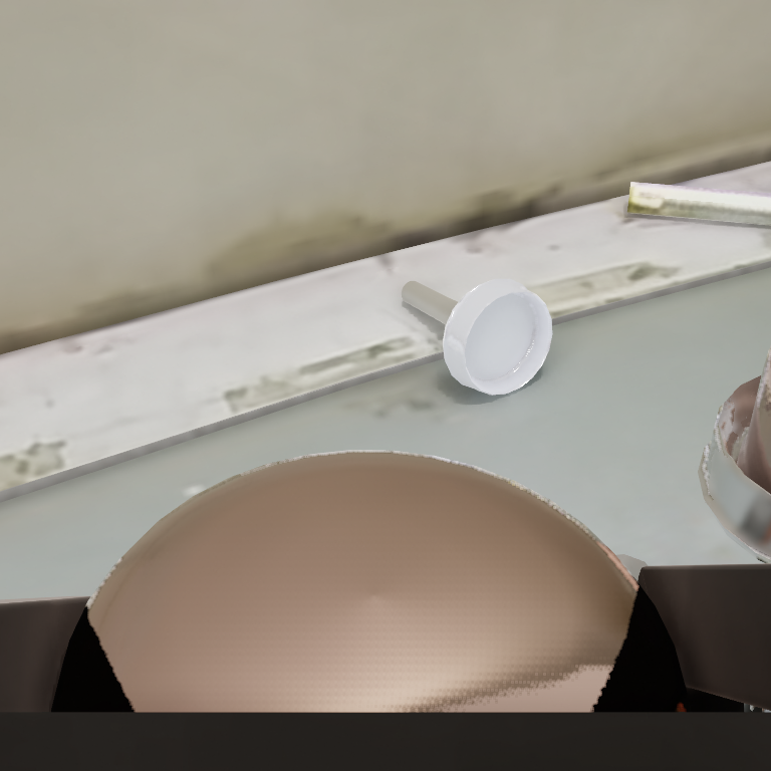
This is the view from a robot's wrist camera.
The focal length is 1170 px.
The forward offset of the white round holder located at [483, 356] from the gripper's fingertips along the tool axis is 17.1 in.
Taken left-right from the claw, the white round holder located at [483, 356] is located 2.4 in right.
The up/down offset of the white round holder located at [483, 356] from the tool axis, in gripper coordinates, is 2.1 in down.
